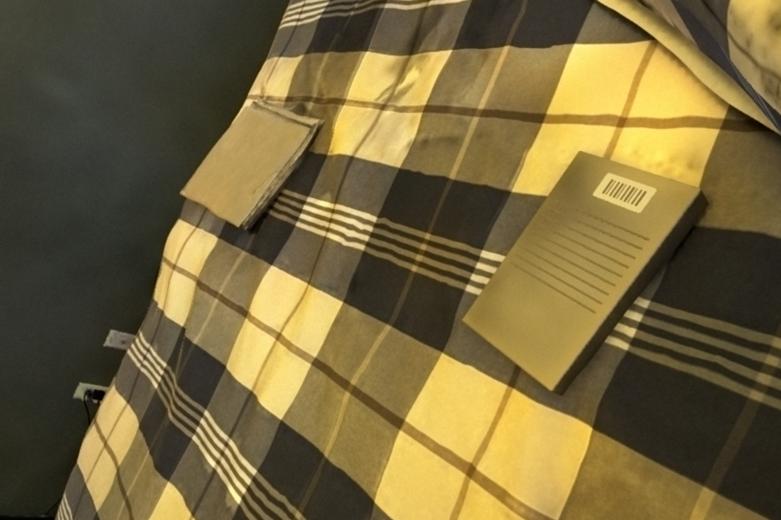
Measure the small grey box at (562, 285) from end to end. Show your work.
Physical size ≈ 17.0 cm
Endpoints: (508, 358), (648, 171)
Size in pixels = √((648 − 508)² + (358 − 171)²) = 234 px
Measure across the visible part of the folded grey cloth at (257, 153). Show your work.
Physical size ≈ 18.7 cm
Endpoints: (214, 214), (289, 111)
Size in pixels = √((289 − 214)² + (214 − 111)²) = 127 px
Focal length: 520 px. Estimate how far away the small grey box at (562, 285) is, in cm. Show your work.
Distance = focal length × physical size ÷ size in pixels = 520 × 17.0 ÷ 234 = 37.8 cm
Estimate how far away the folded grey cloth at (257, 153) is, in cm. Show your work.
Distance = focal length × physical size ÷ size in pixels = 520 × 18.7 ÷ 127 = 76.6 cm
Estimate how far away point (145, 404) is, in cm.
79.9
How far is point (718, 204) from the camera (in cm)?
36.1
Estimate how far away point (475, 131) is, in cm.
53.5
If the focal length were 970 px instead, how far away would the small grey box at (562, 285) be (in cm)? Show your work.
Distance = focal length × physical size ÷ size in pixels = 970 × 17.0 ÷ 234 = 70.5 cm
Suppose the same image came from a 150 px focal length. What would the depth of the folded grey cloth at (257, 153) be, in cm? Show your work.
Distance = focal length × physical size ÷ size in pixels = 150 × 18.7 ÷ 127 = 22.1 cm
